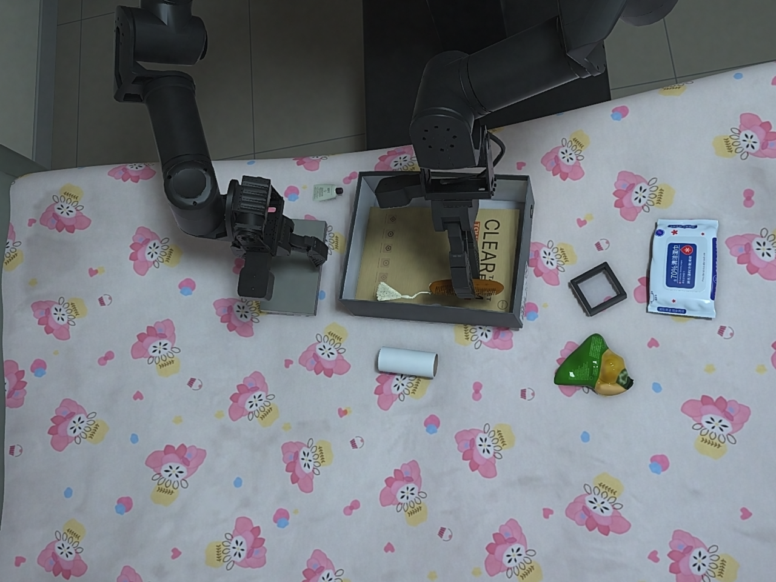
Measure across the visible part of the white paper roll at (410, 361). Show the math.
Physical span ≈ 10.7 cm
Edge pixels: (378, 358), (437, 365)
Span in pixels = sqrt((437 - 378)^2 + (365 - 358)^2) = 59 px
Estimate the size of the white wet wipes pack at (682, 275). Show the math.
Physical span ≈ 16.3 cm
Edge pixels: (681, 315), (684, 220)
Span in pixels = sqrt((684 - 681)^2 + (315 - 220)^2) = 95 px
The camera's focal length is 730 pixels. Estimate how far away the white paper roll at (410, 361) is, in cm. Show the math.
Distance = focal length * physical span / span in pixels = 730 * 10.7 / 59 = 132.4 cm
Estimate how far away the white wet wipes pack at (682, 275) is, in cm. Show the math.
Distance = focal length * physical span / span in pixels = 730 * 16.3 / 95 = 125.3 cm
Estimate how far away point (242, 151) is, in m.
2.188
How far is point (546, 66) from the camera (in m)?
0.829
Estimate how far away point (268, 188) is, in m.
1.094
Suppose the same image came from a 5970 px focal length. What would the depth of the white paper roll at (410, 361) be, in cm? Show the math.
Distance = focal length * physical span / span in pixels = 5970 * 10.7 / 59 = 1082.7 cm
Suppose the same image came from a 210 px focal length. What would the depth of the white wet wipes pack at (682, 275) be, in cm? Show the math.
Distance = focal length * physical span / span in pixels = 210 * 16.3 / 95 = 36.0 cm
